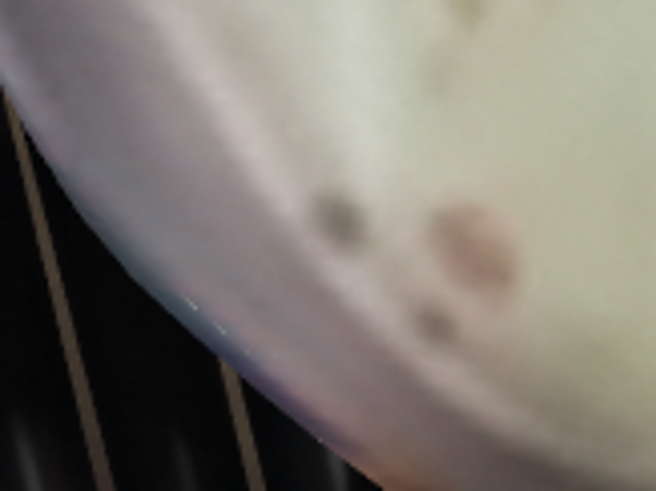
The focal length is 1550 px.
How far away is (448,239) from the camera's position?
73mm

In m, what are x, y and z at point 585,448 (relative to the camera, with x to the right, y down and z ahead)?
(0.013, 0.010, 0.078)

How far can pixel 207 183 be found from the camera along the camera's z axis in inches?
2.67

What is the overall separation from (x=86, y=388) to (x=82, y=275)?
0.038 feet

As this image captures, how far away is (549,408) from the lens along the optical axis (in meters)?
0.08

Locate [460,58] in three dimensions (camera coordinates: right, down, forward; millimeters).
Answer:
(6, -9, 71)

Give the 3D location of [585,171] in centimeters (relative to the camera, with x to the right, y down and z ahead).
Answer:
(1.3, -0.4, 7.6)

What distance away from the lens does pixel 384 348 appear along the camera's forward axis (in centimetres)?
7.3

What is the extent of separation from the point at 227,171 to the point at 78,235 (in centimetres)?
4.8

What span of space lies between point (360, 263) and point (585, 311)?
0.51 inches

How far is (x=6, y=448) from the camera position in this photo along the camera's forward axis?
0.12 m

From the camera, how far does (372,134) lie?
0.07 metres

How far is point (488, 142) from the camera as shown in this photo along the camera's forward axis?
73mm

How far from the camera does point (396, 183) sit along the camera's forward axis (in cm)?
7.1

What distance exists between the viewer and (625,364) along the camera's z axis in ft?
0.26
